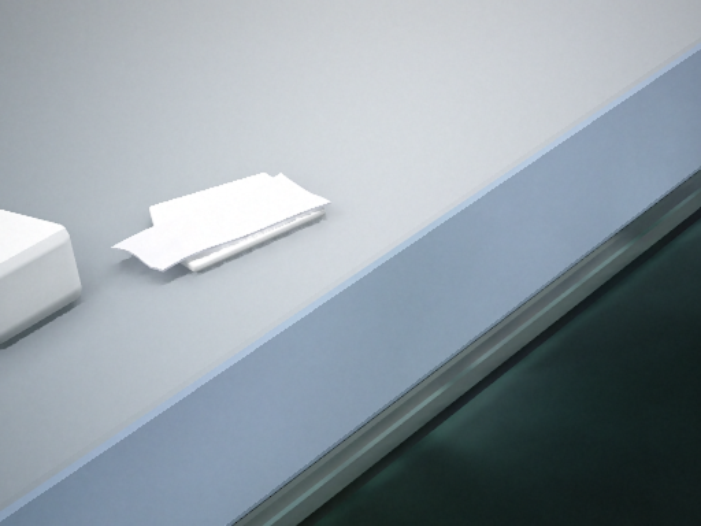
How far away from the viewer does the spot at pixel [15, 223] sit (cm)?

roughly 42.7 centimetres

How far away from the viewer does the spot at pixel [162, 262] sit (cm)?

roughly 43.6 centimetres

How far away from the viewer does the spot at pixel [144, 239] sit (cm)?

roughly 44.4 centimetres

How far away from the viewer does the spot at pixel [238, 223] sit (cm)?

roughly 45.0 centimetres

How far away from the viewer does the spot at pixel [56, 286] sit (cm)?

roughly 42.3 centimetres

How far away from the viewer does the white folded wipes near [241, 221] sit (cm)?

roughly 45.1 centimetres

